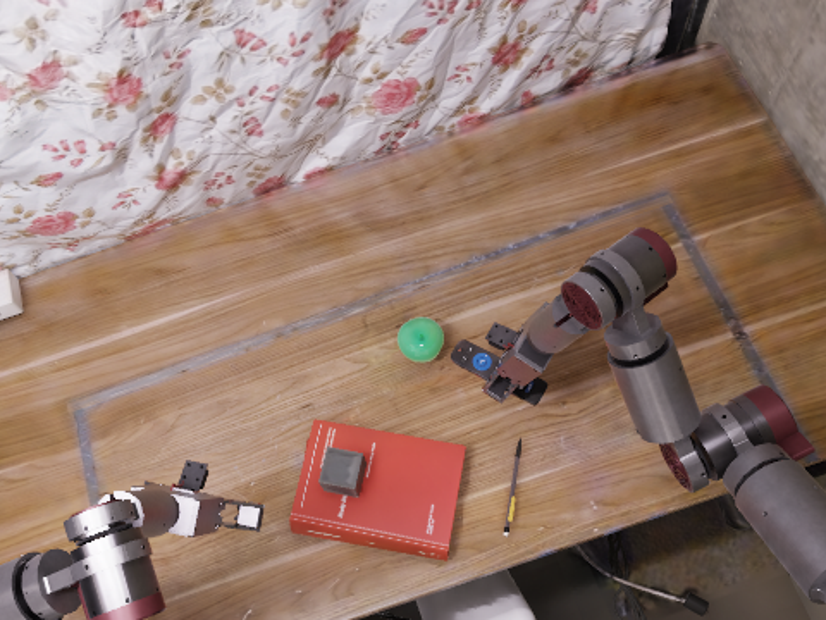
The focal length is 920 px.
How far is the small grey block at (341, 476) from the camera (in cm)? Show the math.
True span ≈ 7.1 cm
Edge pixels: (338, 494), (347, 449)
Span in pixels = sqrt((347 - 338)^2 + (494 - 449)^2) = 46 px
Depth = focal length * true span / span in pixels = 920 * 7.1 / 46 = 142.0 cm
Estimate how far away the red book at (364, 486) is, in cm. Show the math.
True span ≈ 23.3 cm
Edge pixels: (301, 475), (455, 503)
Span in pixels = sqrt((455 - 301)^2 + (503 - 475)^2) = 157 px
Depth = focal length * true span / span in pixels = 920 * 23.3 / 157 = 136.5 cm
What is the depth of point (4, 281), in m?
1.589
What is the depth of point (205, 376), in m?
1.518
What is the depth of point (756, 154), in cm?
155.7
